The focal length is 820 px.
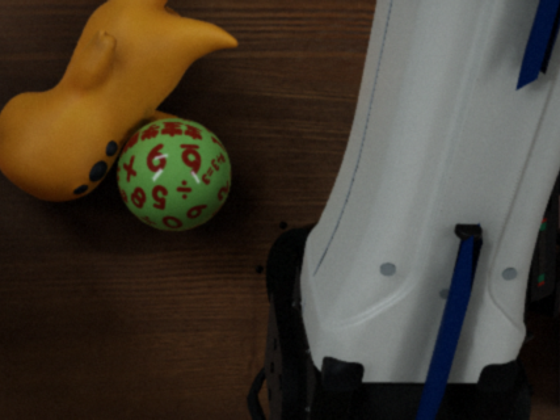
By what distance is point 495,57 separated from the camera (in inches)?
7.13

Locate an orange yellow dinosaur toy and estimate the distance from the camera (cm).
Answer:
(99, 87), 44.7 cm

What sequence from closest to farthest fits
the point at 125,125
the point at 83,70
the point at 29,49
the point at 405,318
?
the point at 405,318
the point at 83,70
the point at 125,125
the point at 29,49

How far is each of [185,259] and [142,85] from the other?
0.115 m

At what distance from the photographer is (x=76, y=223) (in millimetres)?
508

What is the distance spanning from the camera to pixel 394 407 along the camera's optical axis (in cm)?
25.8

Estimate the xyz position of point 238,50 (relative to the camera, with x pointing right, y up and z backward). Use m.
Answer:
(-0.027, 0.101, -0.521)

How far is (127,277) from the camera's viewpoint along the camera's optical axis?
51.2 cm

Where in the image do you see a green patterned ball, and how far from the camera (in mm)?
(188, 183), 453 mm

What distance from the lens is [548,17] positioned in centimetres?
16.9

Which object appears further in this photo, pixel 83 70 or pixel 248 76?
pixel 248 76

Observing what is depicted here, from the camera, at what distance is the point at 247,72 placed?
52.2cm

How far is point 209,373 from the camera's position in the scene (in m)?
0.519

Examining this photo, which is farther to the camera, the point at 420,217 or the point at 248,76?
the point at 248,76

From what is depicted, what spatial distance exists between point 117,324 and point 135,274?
0.108ft

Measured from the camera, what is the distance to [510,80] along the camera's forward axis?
0.185 metres

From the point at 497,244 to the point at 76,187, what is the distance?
29.6 centimetres

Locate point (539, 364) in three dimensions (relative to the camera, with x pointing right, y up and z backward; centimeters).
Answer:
(17.4, -10.4, -54.9)

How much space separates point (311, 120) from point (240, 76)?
53 millimetres
